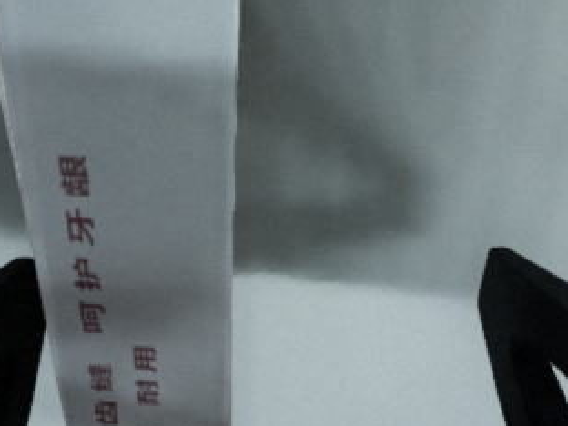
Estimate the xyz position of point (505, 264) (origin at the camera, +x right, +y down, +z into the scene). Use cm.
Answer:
(3.6, 0.8, 10.8)

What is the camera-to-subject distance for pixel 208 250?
3.56 inches

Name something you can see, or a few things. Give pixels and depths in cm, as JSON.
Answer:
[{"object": "folded box", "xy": [110, 213], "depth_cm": 8.8}]

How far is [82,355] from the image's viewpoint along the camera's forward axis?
0.338 feet

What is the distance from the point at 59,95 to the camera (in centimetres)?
7.9

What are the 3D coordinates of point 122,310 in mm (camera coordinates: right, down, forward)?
(-24, 14, 98)

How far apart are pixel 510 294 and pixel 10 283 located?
7.9 centimetres

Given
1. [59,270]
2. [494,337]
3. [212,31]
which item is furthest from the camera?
[494,337]

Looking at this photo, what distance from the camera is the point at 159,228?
89 mm

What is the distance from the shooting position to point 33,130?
3.24 inches

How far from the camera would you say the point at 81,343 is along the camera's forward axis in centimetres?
10.2

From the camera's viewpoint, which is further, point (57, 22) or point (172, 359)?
point (172, 359)

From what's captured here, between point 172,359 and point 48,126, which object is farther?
point 172,359

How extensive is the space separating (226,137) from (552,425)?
0.067m

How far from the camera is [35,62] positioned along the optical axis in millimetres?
77

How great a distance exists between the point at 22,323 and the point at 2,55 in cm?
4.8

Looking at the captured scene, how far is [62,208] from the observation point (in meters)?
0.088

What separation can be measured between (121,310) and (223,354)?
0.055 feet
